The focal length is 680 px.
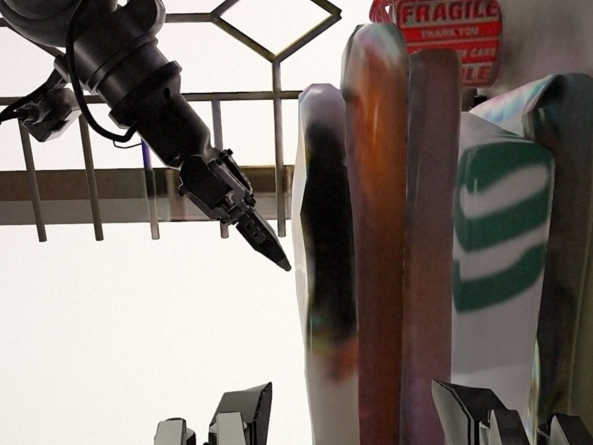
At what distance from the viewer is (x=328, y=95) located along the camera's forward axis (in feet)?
1.11

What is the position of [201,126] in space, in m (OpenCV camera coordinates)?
(-0.078, -0.079, 0.560)

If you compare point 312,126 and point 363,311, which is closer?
point 312,126

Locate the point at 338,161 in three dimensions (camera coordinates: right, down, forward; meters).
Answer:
(0.020, -0.029, 0.323)

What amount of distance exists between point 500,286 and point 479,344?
35mm

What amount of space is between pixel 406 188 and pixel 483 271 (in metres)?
0.06

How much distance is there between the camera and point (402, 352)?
1.208 feet

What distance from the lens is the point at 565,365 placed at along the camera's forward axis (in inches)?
14.86

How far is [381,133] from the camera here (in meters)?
0.32

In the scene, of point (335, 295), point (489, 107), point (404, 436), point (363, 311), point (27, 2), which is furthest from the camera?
point (27, 2)

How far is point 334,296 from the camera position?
307mm

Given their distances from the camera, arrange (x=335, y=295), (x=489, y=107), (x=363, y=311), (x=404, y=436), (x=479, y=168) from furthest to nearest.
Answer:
1. (x=489, y=107)
2. (x=404, y=436)
3. (x=363, y=311)
4. (x=479, y=168)
5. (x=335, y=295)

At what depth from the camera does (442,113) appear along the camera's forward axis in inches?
12.93

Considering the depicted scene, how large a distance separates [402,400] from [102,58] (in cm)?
33.9

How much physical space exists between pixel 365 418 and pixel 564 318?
122mm

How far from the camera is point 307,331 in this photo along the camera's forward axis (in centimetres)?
30.6

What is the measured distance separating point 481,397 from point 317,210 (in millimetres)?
143

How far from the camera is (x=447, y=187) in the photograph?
1.102ft

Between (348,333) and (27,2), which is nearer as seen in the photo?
(348,333)

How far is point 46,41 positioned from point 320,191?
330 mm

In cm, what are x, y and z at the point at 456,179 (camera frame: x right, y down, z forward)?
(8.0, -2.1, 33.8)

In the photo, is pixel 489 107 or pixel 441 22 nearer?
pixel 489 107

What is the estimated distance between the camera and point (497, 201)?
1.091 feet
